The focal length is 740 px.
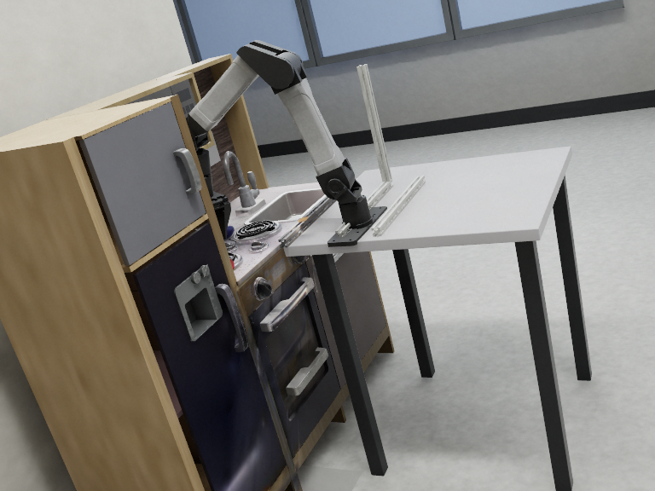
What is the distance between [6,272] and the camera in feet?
4.80

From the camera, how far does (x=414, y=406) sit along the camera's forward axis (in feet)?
6.83

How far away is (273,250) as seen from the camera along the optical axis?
1775 millimetres

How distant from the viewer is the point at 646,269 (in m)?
2.49

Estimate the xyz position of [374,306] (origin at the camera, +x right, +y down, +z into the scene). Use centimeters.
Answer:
(14.7, 18.9, 227.9)

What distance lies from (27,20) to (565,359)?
1.69 m

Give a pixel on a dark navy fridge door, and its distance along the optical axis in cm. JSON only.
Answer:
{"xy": [223, 388], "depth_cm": 158.0}

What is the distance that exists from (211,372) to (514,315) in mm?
1226

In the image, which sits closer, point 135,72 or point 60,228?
point 60,228

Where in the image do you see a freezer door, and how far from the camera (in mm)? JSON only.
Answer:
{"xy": [129, 164], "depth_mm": 1363}

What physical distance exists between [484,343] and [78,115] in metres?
1.39

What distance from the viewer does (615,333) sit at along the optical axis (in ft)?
7.14

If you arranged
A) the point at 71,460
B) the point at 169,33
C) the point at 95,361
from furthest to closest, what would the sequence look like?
1. the point at 169,33
2. the point at 71,460
3. the point at 95,361

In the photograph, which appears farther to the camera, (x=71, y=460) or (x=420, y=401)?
(x=420, y=401)

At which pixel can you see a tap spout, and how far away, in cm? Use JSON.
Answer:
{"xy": [227, 158], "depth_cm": 202.5}

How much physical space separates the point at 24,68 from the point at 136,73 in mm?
390

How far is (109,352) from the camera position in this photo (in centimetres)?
143.3

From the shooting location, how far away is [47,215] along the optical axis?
1.34 meters

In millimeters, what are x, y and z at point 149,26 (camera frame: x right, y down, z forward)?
(-518, -638, 2145)

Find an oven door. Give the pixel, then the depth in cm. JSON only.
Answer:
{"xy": [294, 322], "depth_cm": 187.6}

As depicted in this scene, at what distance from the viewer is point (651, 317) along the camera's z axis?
2212mm
